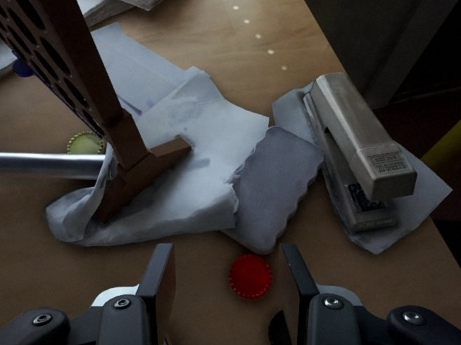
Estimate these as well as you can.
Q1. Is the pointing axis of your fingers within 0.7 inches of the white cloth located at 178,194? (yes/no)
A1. No.

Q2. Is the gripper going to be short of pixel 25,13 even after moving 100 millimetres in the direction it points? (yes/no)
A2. No.

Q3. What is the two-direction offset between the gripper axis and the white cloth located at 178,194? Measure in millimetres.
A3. left: 39, then down: 14

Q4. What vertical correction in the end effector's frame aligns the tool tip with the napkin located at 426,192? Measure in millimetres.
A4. down: 13

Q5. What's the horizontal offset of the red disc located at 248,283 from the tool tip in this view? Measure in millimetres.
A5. right: 16

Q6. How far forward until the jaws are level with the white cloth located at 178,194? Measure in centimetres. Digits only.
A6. 13.9

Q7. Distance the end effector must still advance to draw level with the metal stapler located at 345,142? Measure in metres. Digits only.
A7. 0.135

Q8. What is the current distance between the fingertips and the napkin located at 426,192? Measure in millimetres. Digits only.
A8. 221

